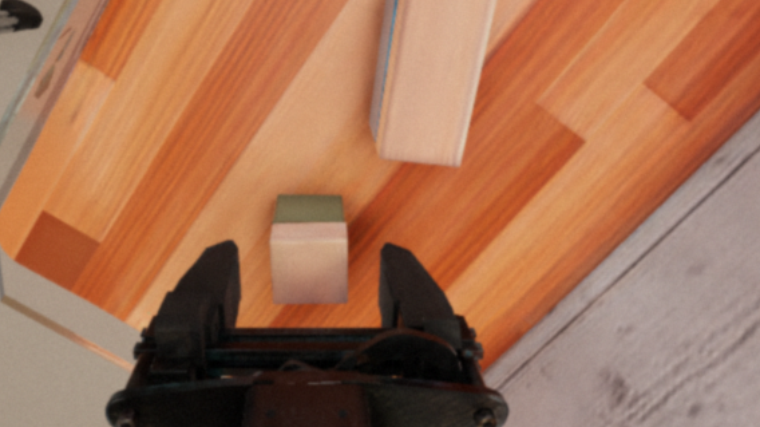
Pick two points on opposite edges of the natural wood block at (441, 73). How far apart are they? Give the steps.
Real size ≈ 3.0 cm
Edge pixels: (388, 65), (478, 80)
Size in pixels = √((478 - 388)² + (80 - 65)²) = 91 px
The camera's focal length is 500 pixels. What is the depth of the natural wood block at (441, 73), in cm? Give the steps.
Distance from the camera = focal length · real size / size in pixels = 500 · 3.0 / 91 = 16.5 cm
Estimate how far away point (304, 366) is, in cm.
13.0
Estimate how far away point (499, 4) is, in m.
0.199
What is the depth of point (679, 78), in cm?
20.9
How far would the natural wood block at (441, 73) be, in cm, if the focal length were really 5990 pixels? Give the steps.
Distance from the camera = focal length · real size / size in pixels = 5990 · 3.0 / 91 = 197.5 cm
